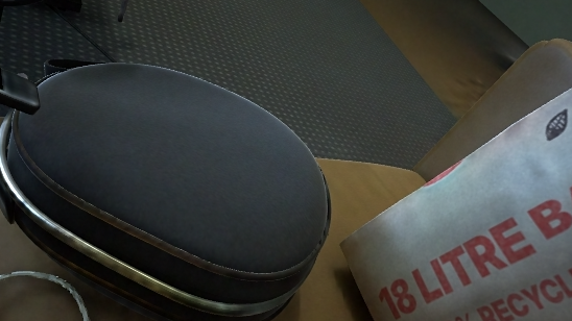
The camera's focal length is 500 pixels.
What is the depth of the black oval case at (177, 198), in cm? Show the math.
Real size ≈ 22.0 cm
Endpoints: (7, 113), (313, 266)
Size in the image = √((313 - 7)² + (266 - 113)²) = 342 px
Distance = focal length · real size / size in the image = 500 · 22.0 / 342 = 32.2 cm
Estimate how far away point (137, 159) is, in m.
0.300
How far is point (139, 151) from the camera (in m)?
0.308
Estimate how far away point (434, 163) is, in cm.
73.0
